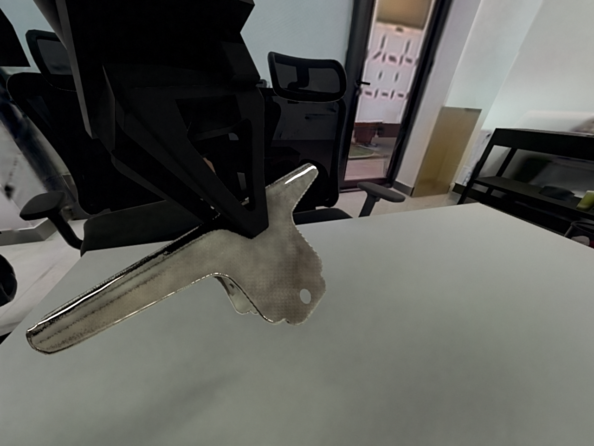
Q: what is distance of the silver metal clip at pixel x=228, y=252 to the camera
A: 0.106m
Q: Find the distance between point x=312, y=219 and the camera.
A: 0.977m
Q: What is the depth separation between point x=193, y=70 and point x=61, y=200, the farther of the two?
A: 0.603m
Q: Need to know how much deeper point x=100, y=127 is than point x=117, y=17.
A: 0.036m
